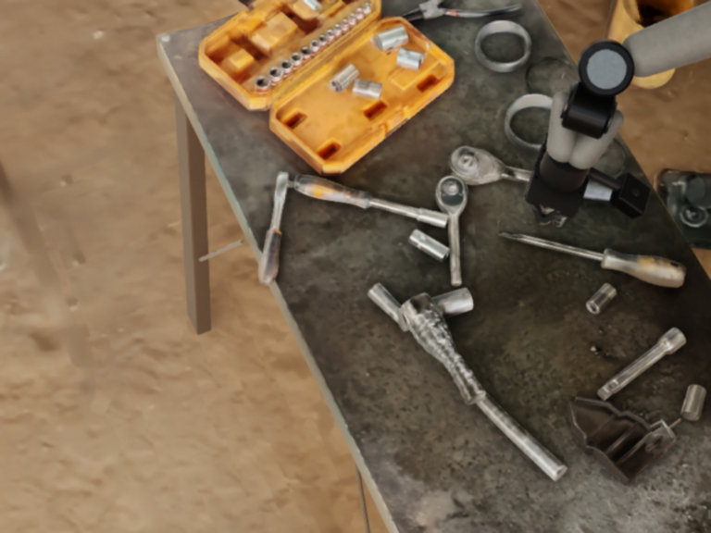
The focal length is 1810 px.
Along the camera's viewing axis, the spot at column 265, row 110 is 8 feet out.
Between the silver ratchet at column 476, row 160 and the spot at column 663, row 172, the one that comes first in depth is the silver ratchet at column 476, row 160.
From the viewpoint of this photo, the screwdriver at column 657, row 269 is 7 feet away.
